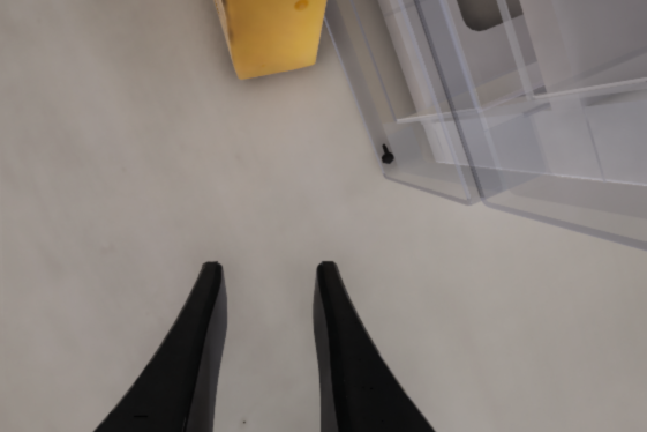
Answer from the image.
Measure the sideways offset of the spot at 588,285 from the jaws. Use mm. right: 144
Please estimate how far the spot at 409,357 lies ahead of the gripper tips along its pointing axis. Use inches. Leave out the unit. 0.4
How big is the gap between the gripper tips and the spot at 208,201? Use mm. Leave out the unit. 53
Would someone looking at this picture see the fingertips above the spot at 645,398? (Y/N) Y
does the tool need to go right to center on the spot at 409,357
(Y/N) Y
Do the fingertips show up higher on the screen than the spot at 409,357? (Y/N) Y
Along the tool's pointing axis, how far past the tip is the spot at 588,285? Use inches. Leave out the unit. 1.2
